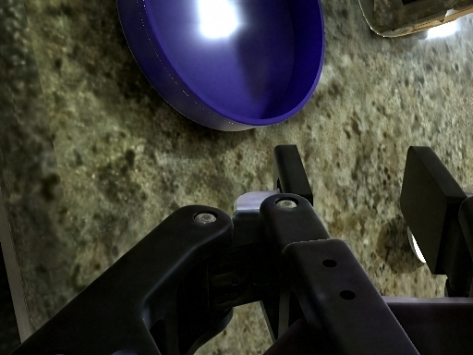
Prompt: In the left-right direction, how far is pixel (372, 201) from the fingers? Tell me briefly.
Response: 5.0 centimetres right, approximately.

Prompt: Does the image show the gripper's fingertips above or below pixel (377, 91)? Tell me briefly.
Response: In the image, the gripper's fingertips are below pixel (377, 91).

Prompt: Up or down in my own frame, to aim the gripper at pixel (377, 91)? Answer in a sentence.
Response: In gripper coordinates, pointing straight at pixel (377, 91) requires the gripper to move down.

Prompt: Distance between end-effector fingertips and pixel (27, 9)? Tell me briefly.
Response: My estimate: 13.8 centimetres.

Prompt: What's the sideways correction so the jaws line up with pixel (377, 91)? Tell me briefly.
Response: Roughly 5.7 centimetres right for pixel (377, 91).

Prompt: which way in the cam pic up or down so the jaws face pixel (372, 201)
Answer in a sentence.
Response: It has to go down to point at pixel (372, 201).

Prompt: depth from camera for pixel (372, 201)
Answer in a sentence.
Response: Pixel (372, 201) sits about 35.0 centimetres away.

